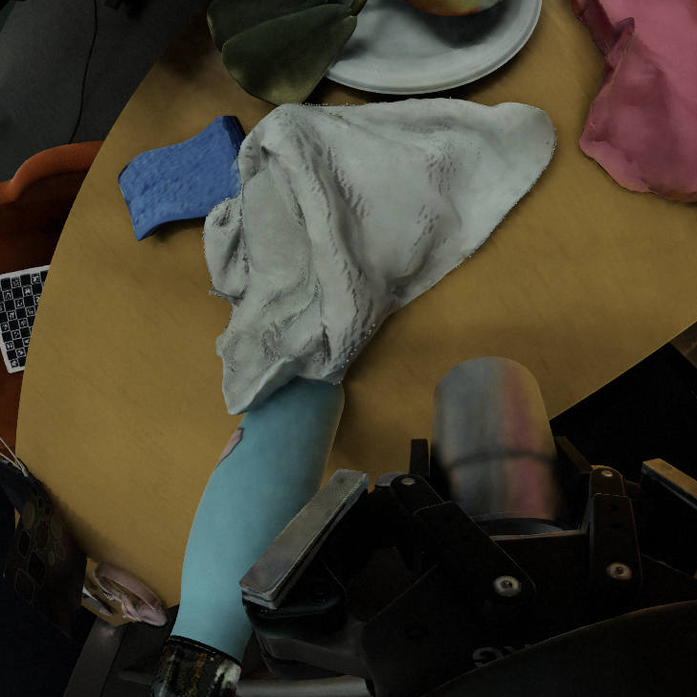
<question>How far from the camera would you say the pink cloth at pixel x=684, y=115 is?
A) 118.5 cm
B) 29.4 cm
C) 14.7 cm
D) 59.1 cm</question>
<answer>C</answer>
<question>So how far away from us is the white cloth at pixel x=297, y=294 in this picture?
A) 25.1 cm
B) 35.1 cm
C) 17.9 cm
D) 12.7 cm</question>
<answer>A</answer>
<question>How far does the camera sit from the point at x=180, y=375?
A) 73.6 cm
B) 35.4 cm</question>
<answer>B</answer>
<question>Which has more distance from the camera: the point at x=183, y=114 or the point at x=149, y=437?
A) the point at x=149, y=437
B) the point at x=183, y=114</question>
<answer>A</answer>
